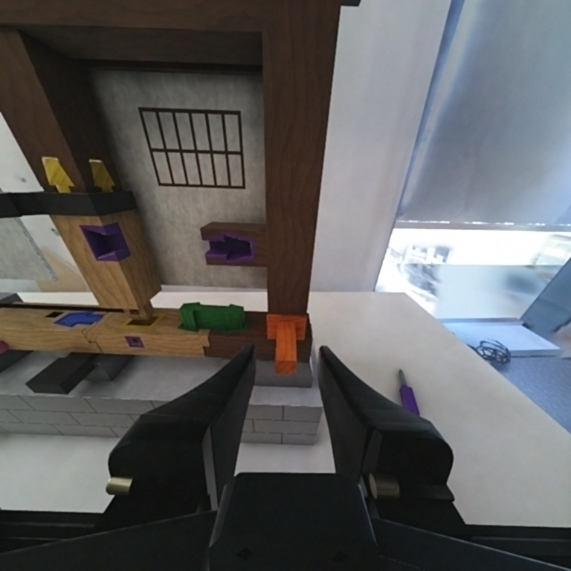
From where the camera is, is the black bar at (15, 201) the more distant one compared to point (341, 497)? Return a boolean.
true

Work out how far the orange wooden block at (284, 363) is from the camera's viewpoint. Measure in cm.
about 11.5 cm

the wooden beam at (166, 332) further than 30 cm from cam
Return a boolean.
false

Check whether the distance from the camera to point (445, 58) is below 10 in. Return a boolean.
false

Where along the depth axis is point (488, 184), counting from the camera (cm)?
about 70.5 cm

